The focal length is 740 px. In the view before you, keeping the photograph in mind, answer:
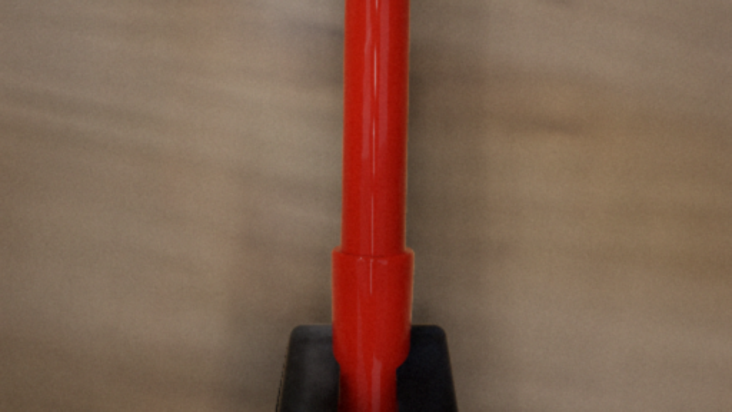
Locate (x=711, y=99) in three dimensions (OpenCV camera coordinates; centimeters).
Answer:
(5.0, -1.5, 10.7)

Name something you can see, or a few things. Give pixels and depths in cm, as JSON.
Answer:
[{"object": "red marker", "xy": [388, 36], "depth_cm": 8.5}]

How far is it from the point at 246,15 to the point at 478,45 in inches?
1.30

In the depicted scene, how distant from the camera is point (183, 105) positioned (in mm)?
106

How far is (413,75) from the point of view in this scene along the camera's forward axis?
4.17 inches

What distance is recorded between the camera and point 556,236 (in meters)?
0.111

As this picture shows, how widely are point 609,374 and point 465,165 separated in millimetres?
40

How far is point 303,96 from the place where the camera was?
4.19 inches

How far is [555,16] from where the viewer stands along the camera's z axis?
0.105m

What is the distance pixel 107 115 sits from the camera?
0.106m

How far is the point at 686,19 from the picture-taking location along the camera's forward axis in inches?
4.14

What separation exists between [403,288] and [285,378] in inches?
0.70

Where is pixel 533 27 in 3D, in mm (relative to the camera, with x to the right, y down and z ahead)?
(24, -25, 105)

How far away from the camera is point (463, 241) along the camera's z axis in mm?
111
